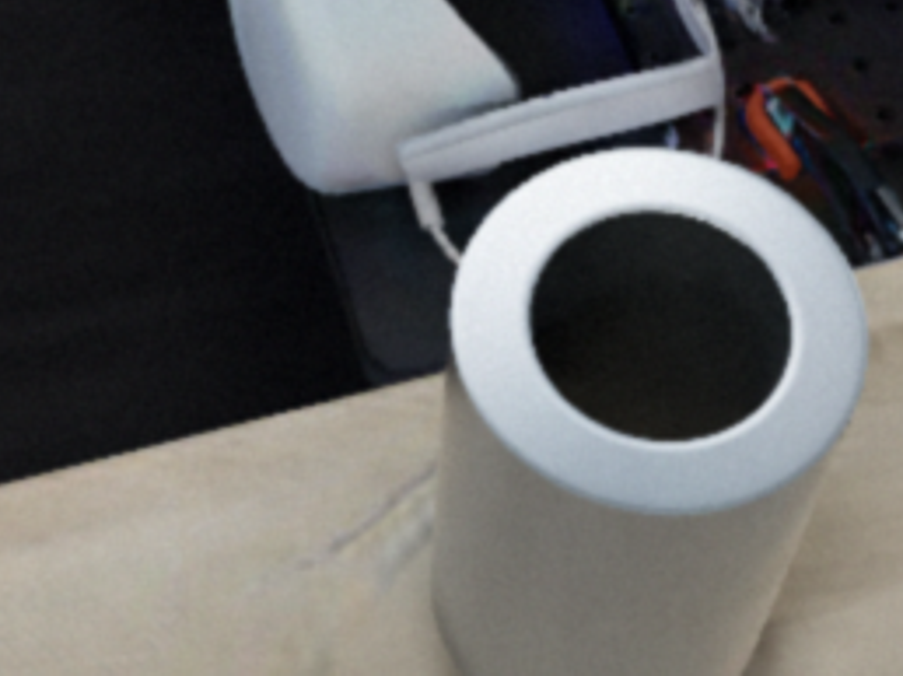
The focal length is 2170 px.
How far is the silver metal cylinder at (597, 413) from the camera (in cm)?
51.3
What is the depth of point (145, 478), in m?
0.65
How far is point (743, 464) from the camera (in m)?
0.50
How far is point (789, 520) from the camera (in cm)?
52.3
